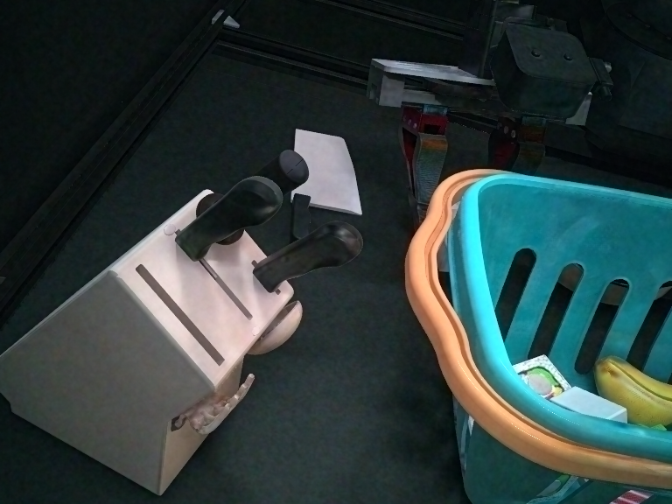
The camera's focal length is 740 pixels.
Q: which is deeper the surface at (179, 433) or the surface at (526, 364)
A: surface at (526, 364)
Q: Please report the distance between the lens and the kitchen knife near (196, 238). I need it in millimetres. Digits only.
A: 299
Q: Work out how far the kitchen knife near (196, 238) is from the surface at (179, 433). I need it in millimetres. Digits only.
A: 100
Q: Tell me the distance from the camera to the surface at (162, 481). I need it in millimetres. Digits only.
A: 349
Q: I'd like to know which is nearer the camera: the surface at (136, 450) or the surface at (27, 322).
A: surface at (136, 450)
